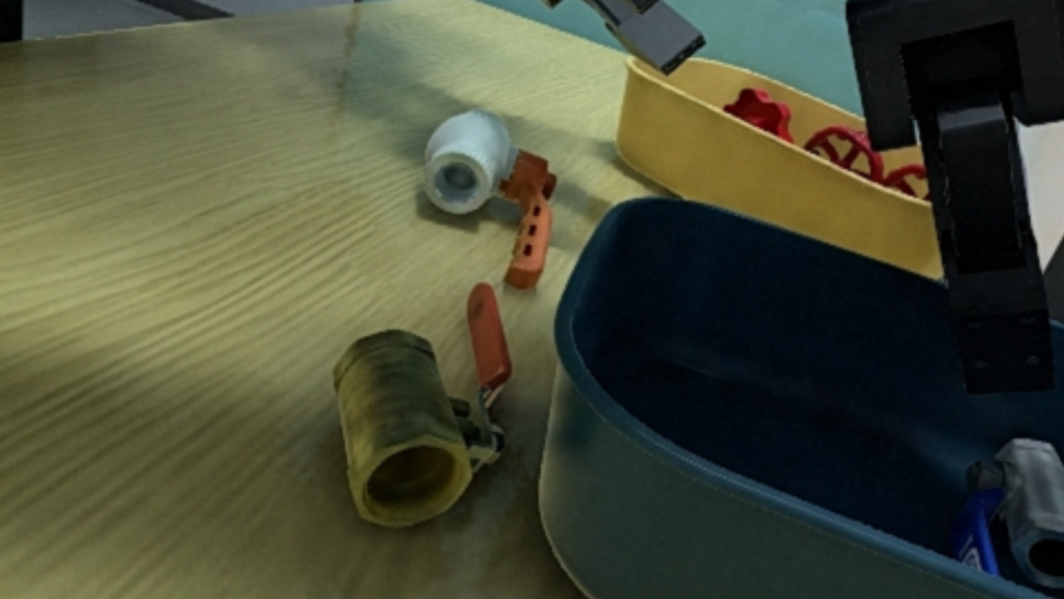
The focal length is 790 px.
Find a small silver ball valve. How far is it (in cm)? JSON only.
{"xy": [1045, 526], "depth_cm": 25.3}
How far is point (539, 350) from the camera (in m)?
0.307
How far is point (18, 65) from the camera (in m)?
0.413
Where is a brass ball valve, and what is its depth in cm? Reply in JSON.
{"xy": [437, 442], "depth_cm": 20.2}
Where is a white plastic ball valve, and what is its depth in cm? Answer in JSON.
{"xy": [477, 170], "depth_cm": 37.2}
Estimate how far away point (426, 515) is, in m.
0.213
